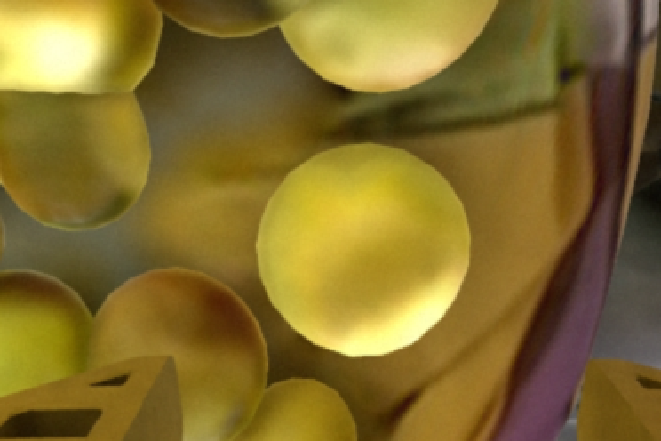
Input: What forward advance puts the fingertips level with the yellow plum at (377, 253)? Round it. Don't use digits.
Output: three centimetres
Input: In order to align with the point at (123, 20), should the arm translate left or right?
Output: left
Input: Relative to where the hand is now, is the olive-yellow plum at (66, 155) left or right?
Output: left
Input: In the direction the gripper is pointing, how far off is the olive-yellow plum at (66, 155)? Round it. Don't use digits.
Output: two centimetres
